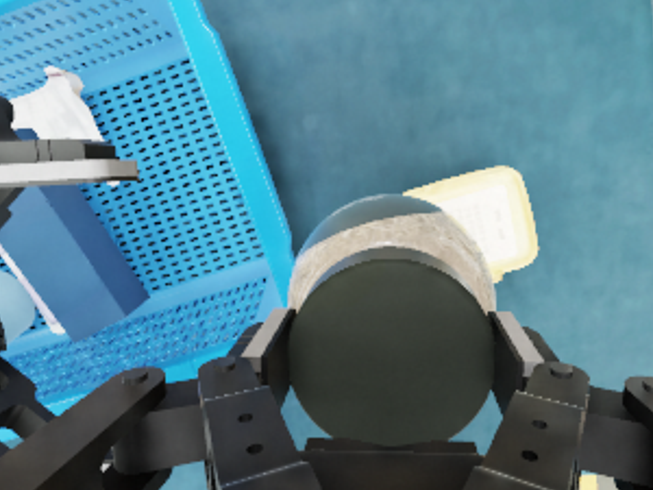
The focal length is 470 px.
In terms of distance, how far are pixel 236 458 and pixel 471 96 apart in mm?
341

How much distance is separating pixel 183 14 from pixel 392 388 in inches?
9.38

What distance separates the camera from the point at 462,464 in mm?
78

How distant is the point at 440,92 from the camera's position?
35.5 cm

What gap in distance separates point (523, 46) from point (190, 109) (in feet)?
0.877

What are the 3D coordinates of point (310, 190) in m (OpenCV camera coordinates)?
(-0.010, -0.046, 0.388)

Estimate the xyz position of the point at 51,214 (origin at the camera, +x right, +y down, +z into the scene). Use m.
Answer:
(-0.199, -0.024, 0.368)

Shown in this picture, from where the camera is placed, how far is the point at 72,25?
1.041 feet

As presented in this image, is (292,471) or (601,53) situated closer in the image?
(292,471)

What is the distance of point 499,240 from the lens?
11.92 inches

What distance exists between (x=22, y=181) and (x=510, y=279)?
0.342 meters

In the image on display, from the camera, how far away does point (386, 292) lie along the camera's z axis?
0.442 ft

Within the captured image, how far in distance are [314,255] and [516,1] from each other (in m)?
0.293

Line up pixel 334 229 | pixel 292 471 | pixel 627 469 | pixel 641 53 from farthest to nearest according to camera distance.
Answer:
pixel 641 53 → pixel 334 229 → pixel 627 469 → pixel 292 471

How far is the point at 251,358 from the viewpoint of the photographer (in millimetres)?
121

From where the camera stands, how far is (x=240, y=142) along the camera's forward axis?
0.281m

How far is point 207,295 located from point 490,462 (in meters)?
0.358

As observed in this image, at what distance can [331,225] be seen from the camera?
6.90 inches

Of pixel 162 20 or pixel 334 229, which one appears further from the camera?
pixel 162 20

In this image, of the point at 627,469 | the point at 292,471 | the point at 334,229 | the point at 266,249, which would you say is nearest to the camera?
the point at 292,471

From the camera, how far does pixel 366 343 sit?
13.9 centimetres

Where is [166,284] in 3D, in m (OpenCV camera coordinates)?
(-0.134, 0.032, 0.425)
